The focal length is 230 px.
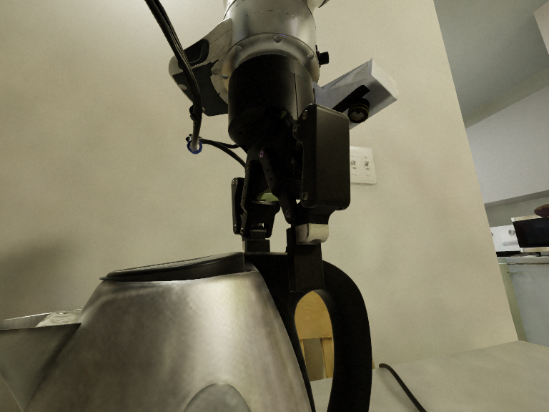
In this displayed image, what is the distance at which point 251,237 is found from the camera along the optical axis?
20.2 centimetres

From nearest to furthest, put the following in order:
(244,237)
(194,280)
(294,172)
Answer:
(194,280) < (294,172) < (244,237)

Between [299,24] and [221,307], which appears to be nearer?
[221,307]

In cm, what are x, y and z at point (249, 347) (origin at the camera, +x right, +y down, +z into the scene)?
(-1.1, 6.1, 10.0)

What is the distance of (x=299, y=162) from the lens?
166 millimetres

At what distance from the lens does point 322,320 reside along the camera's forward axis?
0.470 m

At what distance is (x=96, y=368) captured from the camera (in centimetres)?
8.4

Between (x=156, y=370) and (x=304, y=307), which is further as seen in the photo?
(x=304, y=307)

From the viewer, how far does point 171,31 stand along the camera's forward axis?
5.58 inches

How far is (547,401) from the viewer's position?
304 millimetres

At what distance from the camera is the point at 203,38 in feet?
0.646

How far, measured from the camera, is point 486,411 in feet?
0.950

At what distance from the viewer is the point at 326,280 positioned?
173 mm

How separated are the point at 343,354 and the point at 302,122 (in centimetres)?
17.6

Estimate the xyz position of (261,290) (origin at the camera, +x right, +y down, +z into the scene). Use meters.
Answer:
(-0.007, 0.047, 0.128)

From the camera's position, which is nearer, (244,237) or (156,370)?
(156,370)

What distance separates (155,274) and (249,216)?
10.2 cm

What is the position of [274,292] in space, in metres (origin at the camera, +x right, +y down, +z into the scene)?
(0.000, 0.055, 0.148)

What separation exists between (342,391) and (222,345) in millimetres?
136

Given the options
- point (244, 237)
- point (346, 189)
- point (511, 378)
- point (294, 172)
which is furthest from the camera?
point (511, 378)

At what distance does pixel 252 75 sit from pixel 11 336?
0.191 metres

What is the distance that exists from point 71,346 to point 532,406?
0.502 m
